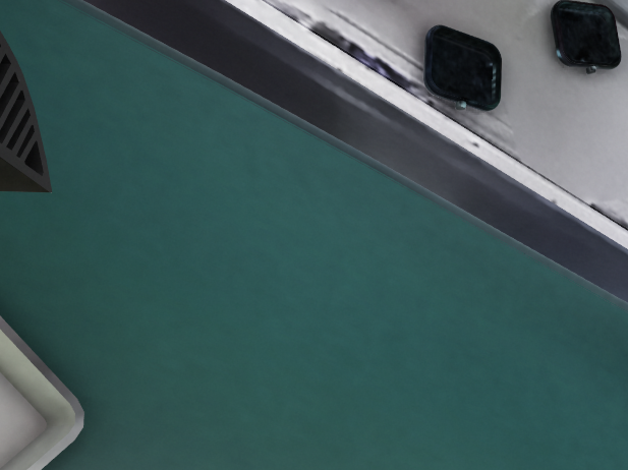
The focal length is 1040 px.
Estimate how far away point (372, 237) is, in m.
0.461
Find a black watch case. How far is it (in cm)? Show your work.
Pixel: (574, 20)
Opposite edges: (580, 1), (592, 74)
Span in the image = √((592 - 580)² + (74 - 1)²) = 74 px
Actual span ≈ 4.2 cm
Depth = focal length · actual span / span in the image = 1040 · 4.2 / 74 = 59.0 cm
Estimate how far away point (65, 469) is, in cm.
37.6
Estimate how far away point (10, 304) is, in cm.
37.3
